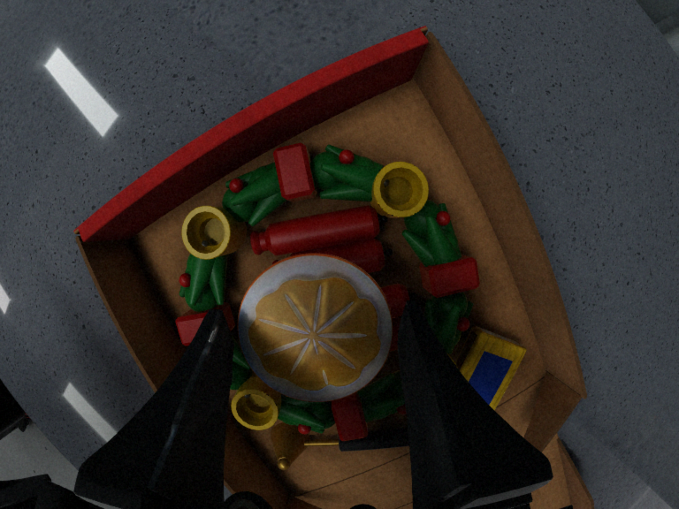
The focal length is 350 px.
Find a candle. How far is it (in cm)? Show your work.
Position in the image: (279, 236)
Endpoints: (251, 243), (387, 218)
Size in the image = √((387 - 251)² + (243 - 218)²) = 138 px
Actual size ≈ 6.5 cm
Depth = focal length × actual size / size in the image = 350 × 6.5 / 138 = 16.5 cm
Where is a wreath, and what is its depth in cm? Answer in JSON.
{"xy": [399, 182], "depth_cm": 15.9}
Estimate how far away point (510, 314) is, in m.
0.178
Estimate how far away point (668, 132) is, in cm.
16.9
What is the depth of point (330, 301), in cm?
11.9
